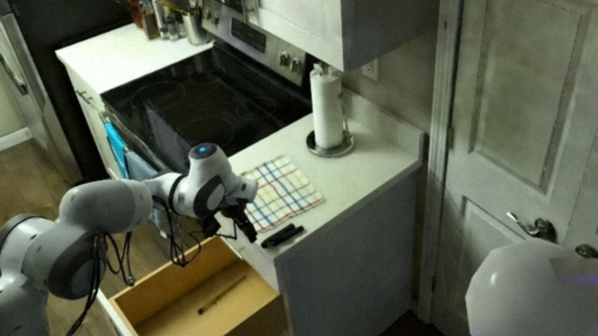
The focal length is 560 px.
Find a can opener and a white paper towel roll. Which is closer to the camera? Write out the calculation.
Can opener: at (283, 234), depth ≈ 165.4 cm
White paper towel roll: at (329, 137), depth ≈ 195.0 cm
Compare the depths: 165.4 < 195.0
Closer: can opener
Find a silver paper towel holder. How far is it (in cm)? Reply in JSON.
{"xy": [321, 151], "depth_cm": 196.6}
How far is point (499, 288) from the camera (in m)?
0.37
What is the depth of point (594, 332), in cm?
34.8
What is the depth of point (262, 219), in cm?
173.6
